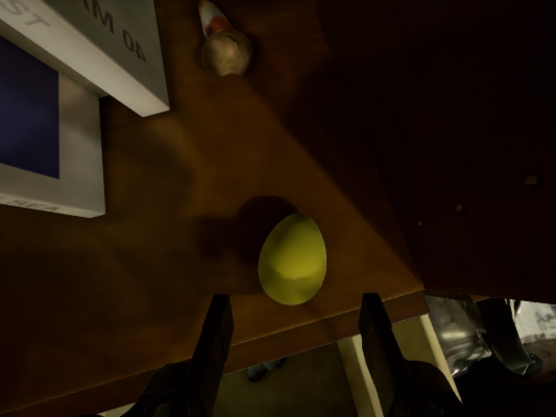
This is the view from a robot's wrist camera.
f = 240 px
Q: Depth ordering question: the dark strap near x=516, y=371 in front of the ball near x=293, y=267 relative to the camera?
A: no
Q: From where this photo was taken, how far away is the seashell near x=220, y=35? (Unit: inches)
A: around 6.4 in
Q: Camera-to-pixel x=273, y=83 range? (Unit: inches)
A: around 7.3 in
